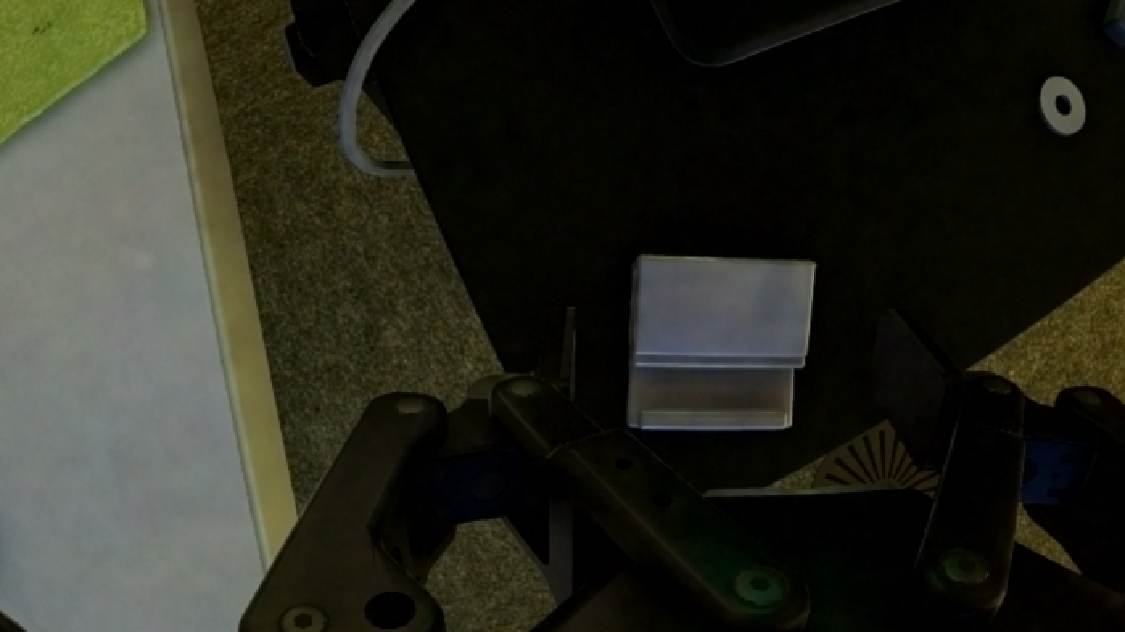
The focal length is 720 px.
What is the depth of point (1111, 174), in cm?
19.4
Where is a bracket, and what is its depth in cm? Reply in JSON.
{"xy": [717, 312], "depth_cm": 16.8}
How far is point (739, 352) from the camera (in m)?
0.169
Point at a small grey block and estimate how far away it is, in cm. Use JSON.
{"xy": [1122, 4], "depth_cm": 19.0}
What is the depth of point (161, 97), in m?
0.208
